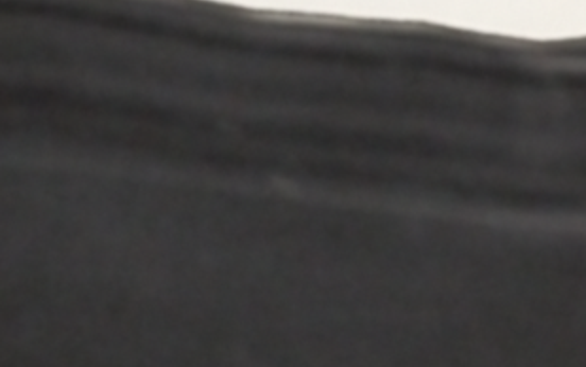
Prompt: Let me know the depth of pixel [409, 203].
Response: I'd estimate 7.0 cm.

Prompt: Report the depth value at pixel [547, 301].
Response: 6.8 cm.

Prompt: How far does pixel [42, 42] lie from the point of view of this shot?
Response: 7.0 cm, roughly.

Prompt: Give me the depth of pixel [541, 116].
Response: It's roughly 6.6 cm from the lens.

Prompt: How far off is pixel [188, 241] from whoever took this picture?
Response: Around 7.0 cm.

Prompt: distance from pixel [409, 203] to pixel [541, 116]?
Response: My estimate is 0.7 cm.

